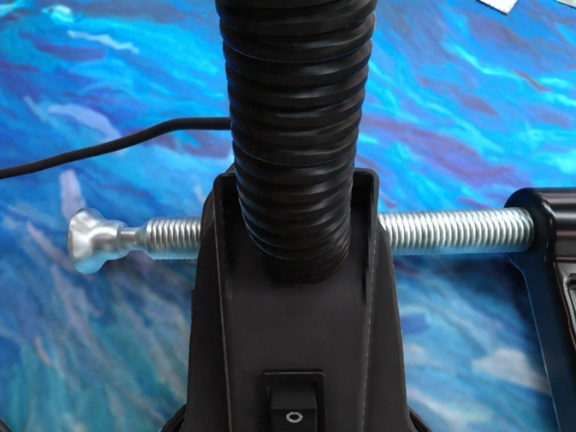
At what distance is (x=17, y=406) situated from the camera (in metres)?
0.145

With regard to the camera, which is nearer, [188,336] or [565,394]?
[565,394]

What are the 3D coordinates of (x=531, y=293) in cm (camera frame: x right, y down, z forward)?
(8.5, 2.7, 13.7)

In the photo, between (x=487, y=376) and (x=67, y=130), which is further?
(x=67, y=130)

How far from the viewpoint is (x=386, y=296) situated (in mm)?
98

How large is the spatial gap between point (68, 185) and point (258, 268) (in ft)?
0.402

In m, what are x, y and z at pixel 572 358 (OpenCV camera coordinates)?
(0.086, 0.043, 0.119)

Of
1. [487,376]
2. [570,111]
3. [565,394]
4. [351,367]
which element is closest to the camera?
[351,367]

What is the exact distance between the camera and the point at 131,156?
172mm

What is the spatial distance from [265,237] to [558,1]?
207mm

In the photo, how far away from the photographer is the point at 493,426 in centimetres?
13.9

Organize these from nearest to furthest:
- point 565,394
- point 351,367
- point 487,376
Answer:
point 351,367, point 565,394, point 487,376

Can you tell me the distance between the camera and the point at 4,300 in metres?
0.156

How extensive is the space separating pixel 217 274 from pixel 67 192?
10.7 cm

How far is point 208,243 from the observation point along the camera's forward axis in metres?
0.099

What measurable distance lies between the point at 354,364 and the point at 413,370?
73 millimetres

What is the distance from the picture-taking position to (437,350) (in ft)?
0.482

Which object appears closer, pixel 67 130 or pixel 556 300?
pixel 556 300

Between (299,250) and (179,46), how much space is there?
0.154 meters

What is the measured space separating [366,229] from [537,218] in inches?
3.01

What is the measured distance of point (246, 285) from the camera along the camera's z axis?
0.087m

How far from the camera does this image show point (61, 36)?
7.46 inches

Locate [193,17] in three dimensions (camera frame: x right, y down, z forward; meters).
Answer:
(-0.046, -0.097, 0.191)
